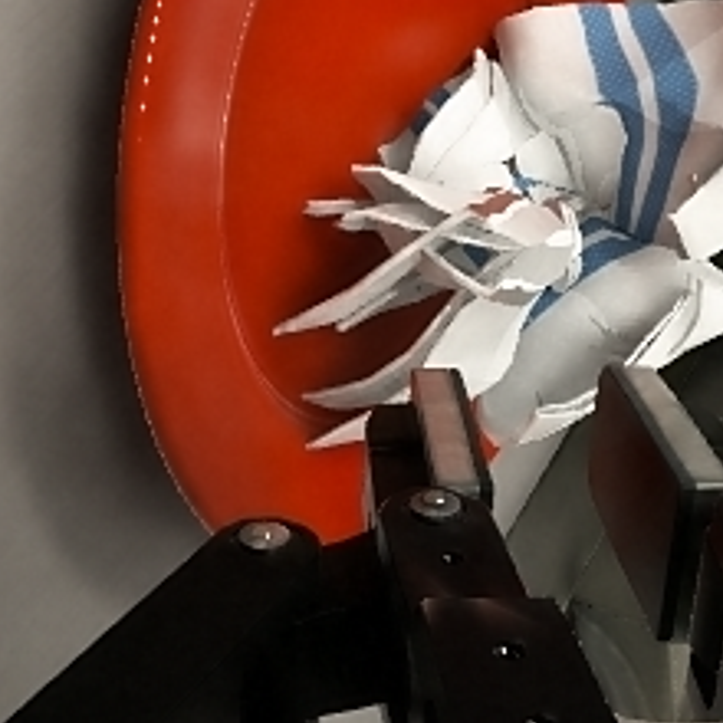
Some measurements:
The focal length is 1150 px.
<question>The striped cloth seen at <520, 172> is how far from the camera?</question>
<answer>around 35.3 centimetres</answer>
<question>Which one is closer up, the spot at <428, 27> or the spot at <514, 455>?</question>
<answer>the spot at <428, 27></answer>
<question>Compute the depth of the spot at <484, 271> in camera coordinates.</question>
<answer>around 28.7 centimetres</answer>
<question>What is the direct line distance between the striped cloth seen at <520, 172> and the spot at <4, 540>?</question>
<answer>around 18.7 centimetres</answer>
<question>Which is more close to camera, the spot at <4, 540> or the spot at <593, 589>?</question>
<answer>the spot at <4, 540></answer>
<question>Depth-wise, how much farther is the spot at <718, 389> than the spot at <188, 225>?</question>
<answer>around 32.3 centimetres</answer>
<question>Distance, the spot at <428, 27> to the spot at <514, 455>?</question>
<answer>around 23.8 centimetres</answer>
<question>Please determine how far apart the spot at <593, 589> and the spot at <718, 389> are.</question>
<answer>around 12.9 centimetres</answer>
